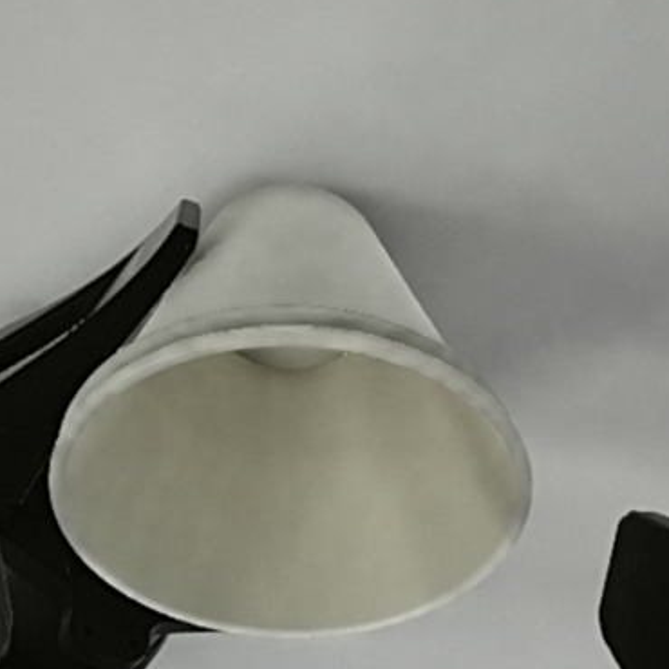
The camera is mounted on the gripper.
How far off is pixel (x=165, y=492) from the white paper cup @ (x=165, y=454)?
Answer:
0.3 inches
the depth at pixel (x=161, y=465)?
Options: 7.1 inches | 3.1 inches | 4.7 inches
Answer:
4.7 inches
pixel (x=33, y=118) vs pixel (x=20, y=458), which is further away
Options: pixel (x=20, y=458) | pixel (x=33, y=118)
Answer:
pixel (x=33, y=118)
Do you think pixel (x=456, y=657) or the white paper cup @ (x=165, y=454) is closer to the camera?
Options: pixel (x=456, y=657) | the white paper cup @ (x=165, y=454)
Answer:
the white paper cup @ (x=165, y=454)
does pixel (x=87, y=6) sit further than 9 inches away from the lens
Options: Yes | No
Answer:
No
